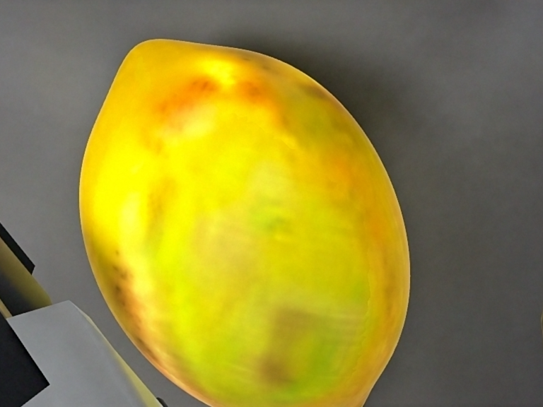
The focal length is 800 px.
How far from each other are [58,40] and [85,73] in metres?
0.010

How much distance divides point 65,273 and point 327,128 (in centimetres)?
9.9

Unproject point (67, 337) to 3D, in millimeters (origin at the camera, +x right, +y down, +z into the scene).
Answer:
(-9, 6, 36)

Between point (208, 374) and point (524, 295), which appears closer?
point (208, 374)

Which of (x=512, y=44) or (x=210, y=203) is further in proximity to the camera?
(x=512, y=44)

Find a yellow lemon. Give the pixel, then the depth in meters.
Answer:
(176,213), 0.142 meters

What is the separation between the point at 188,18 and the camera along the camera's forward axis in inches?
7.75

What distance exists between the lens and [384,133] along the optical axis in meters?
0.198

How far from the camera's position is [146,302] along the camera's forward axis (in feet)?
0.487

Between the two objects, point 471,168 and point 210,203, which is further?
point 471,168

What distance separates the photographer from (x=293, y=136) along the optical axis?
0.147 metres

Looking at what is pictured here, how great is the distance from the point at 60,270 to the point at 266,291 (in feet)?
0.308

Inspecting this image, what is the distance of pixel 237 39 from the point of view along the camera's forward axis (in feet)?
0.645

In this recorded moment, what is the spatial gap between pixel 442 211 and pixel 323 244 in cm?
6.5

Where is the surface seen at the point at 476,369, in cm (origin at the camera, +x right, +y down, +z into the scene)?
(5.3, 4.3, 20.9)

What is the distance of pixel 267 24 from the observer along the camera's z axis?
19.5 centimetres

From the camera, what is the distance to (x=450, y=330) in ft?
0.680

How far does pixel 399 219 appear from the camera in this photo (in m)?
0.163
